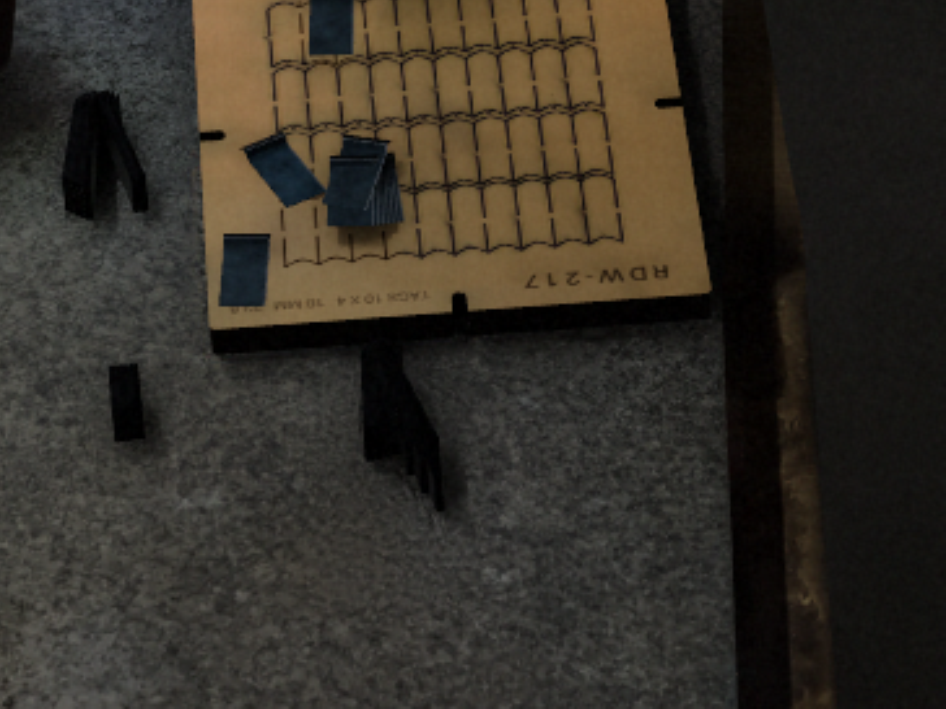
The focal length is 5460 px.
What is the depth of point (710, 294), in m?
2.74
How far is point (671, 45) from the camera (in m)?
2.87
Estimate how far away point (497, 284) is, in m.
2.75
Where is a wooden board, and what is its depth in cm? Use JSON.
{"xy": [508, 42], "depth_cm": 288.5}
